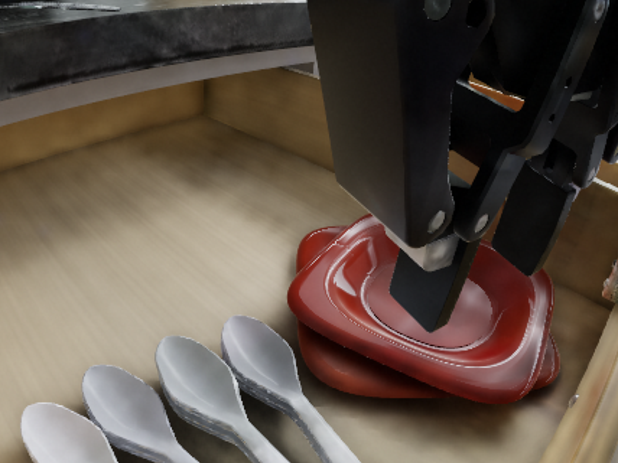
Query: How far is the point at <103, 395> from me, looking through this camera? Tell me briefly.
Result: 200 millimeters.
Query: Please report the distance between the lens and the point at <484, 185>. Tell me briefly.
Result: It's 105 millimeters away.
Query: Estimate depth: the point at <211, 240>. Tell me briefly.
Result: Looks like 340 millimeters.
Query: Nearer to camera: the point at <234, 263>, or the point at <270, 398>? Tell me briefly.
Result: I'd say the point at <270, 398>.
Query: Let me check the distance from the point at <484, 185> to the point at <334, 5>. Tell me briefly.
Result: Close to 53 millimeters.
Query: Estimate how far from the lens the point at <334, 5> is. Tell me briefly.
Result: The depth is 76 millimeters.
